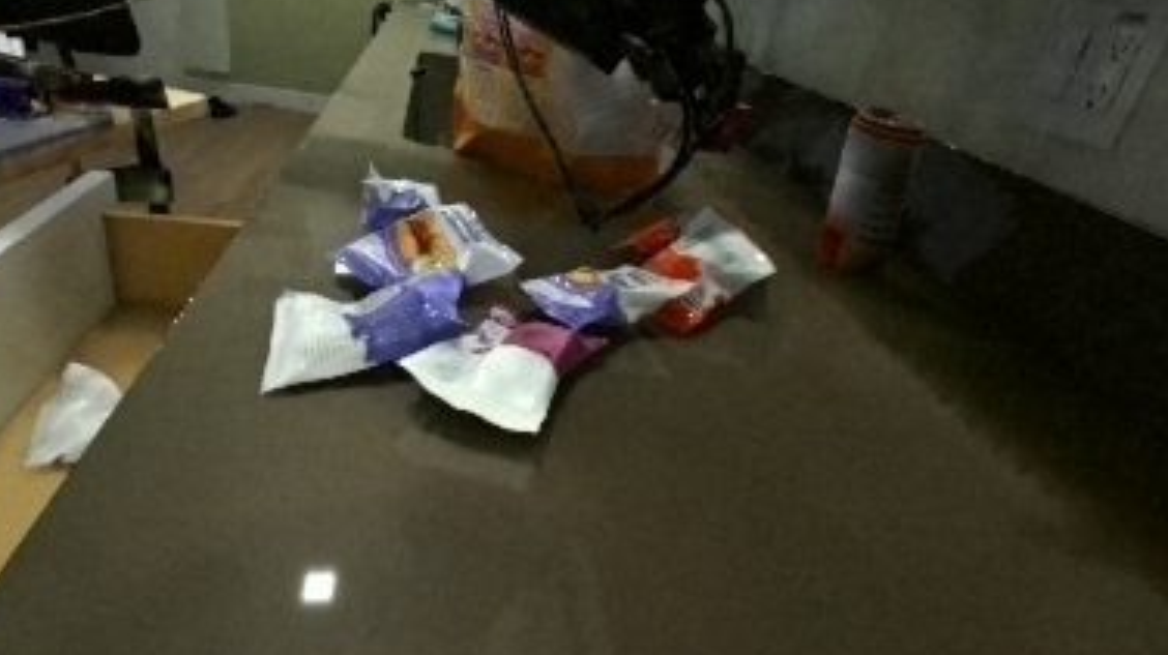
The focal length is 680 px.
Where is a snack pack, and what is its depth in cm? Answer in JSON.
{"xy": [389, 330], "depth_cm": 34.4}
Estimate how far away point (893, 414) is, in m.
0.407
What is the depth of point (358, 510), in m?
0.265
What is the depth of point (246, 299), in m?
0.391
